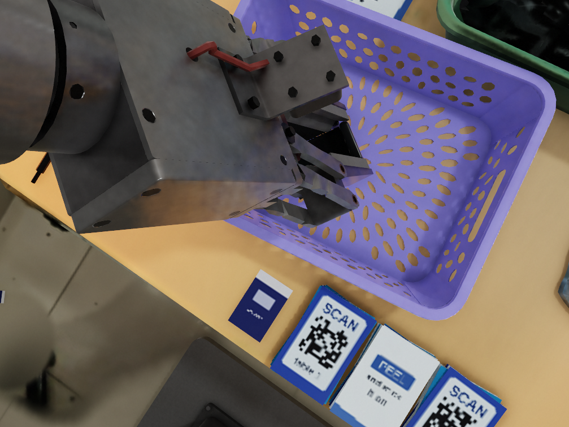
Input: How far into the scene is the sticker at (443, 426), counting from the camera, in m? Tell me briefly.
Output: Depth: 0.323 m.
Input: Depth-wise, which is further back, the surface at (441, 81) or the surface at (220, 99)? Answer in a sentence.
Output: The surface at (441, 81) sits farther back.
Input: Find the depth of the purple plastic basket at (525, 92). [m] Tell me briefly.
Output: Estimated at 0.303 m.
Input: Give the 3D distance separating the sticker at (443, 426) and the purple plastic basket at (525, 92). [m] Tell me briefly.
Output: About 0.251 m.
